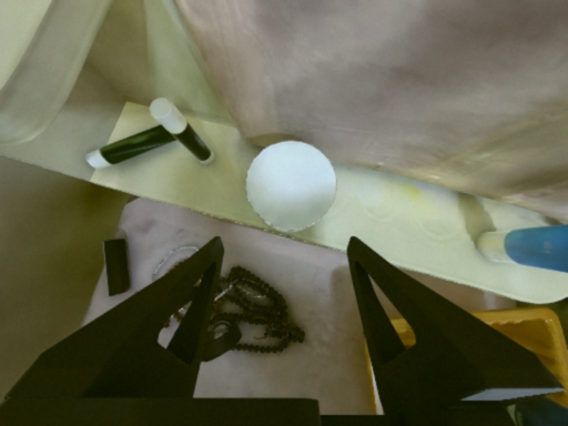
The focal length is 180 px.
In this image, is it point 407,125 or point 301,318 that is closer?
point 407,125

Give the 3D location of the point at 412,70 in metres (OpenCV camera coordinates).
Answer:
(0.055, -0.061, 0.078)

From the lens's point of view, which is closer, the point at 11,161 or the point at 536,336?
the point at 536,336

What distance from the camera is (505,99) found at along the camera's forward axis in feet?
0.272

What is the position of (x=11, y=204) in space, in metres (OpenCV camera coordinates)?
(-0.426, -0.013, 0.281)

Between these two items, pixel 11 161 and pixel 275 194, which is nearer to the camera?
pixel 275 194

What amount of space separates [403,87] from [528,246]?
0.161 meters

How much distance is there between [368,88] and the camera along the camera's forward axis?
0.298ft

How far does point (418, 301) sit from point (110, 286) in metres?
0.332

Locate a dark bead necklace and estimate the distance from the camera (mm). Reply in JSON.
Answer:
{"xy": [286, 335], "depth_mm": 235}

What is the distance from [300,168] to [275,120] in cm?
4.4

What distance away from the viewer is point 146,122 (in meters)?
0.194

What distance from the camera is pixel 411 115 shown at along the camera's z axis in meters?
0.104

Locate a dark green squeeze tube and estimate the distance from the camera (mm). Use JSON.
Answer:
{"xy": [127, 146], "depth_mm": 173}

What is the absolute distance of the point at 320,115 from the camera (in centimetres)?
11.9

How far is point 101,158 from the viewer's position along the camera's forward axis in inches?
6.68

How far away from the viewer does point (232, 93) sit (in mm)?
121

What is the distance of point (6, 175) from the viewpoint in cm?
26.9
